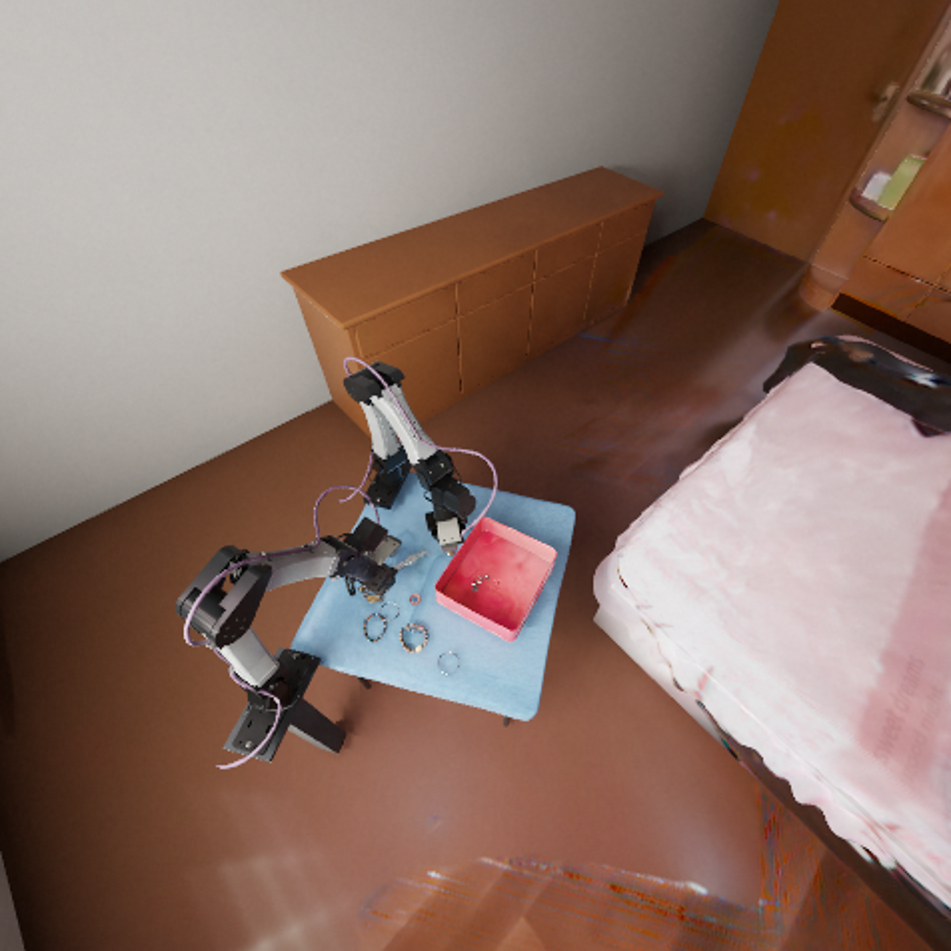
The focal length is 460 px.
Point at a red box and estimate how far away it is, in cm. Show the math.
Position in the image: (494, 612)
Endpoints: (470, 621), (518, 531)
Span in the image = sqrt((518 - 470)^2 + (621 - 531)^2) = 102 px
True span: about 26.5 cm
Depth = focal length * true span / span in the image = 460 * 26.5 / 102 = 119.5 cm
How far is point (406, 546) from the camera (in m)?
1.273
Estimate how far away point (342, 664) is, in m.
1.071
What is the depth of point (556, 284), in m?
2.331
